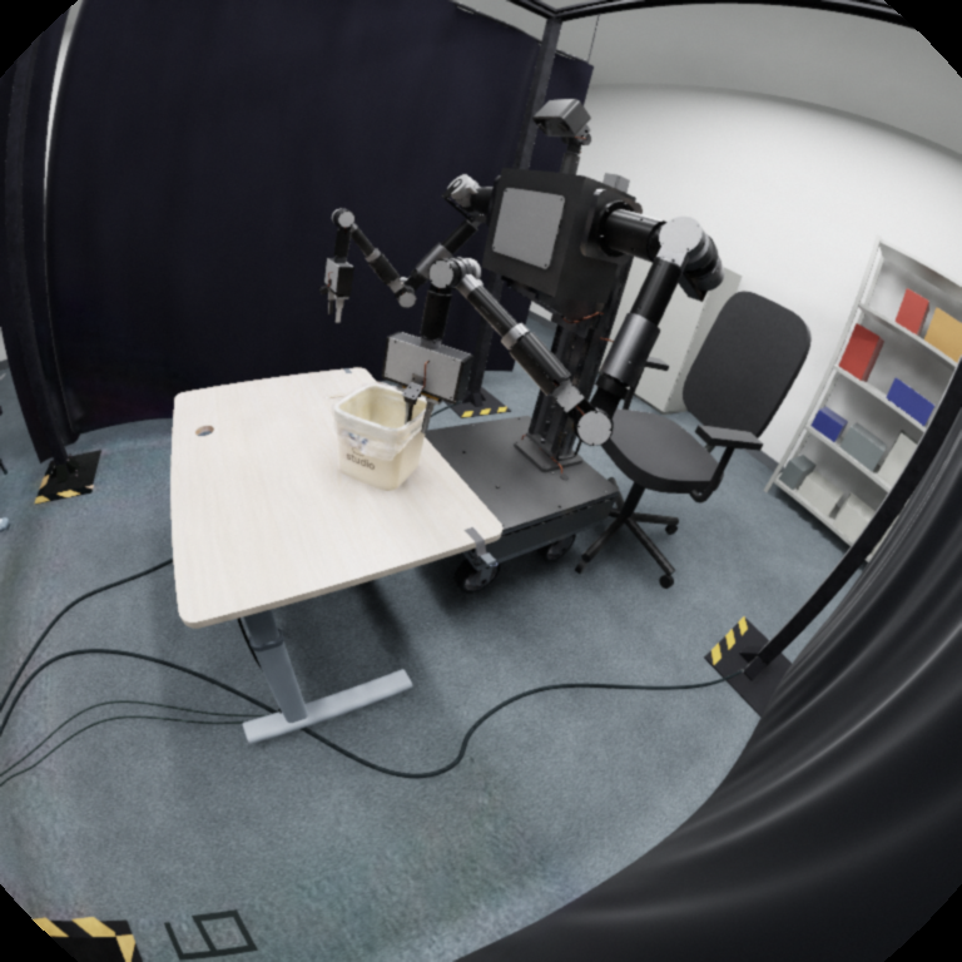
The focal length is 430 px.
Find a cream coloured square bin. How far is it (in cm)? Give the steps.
Position in the image: (392, 477)
Endpoints: (338, 464), (419, 460)
Span in pixels = √((419 - 338)² + (464 - 460)²) = 81 px
Physical span ≈ 17.1 cm
Depth = focal length × physical span / span in pixels = 430 × 17.1 / 81 = 90.8 cm
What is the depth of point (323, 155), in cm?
139.5
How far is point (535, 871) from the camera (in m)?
0.71
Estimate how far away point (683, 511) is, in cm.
203.4
